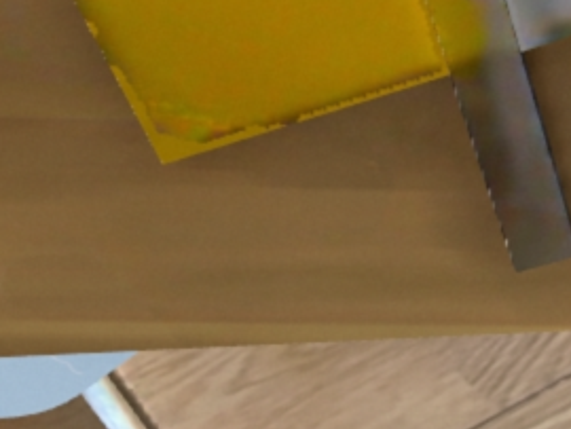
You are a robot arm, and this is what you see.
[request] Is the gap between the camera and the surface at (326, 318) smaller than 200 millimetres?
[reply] yes
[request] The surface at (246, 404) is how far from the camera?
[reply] 731 millimetres
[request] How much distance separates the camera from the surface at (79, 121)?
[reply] 79 millimetres
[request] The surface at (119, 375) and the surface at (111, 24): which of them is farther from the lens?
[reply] the surface at (119, 375)
